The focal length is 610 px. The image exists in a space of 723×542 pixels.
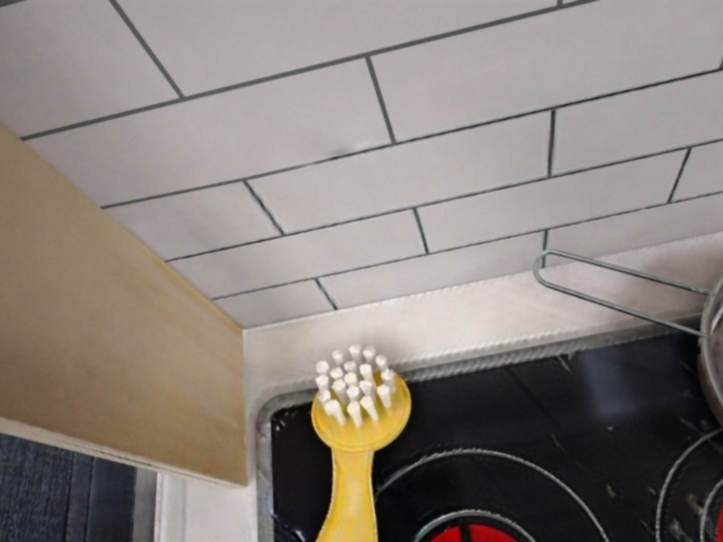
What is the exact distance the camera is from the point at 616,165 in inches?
8.33

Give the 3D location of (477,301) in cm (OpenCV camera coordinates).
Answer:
(5.3, 1.4, 27.8)

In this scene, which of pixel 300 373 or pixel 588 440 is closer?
pixel 588 440

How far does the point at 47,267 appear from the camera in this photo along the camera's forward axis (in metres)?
0.17

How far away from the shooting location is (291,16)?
14.4 cm

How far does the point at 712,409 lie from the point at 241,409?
0.20 m

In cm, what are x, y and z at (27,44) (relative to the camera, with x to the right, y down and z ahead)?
(-7.6, -5.2, 14.5)

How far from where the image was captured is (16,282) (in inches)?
6.24

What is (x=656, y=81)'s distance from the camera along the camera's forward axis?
0.17 m

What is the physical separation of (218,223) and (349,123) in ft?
0.22

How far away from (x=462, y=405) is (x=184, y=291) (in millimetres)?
122

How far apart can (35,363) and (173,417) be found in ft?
0.22

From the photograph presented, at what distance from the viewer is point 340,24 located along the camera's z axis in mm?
147

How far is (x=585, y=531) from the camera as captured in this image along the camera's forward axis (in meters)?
0.22

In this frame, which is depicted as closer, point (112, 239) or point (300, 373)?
point (112, 239)

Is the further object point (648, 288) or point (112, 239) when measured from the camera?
point (648, 288)

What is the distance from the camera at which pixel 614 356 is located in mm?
249
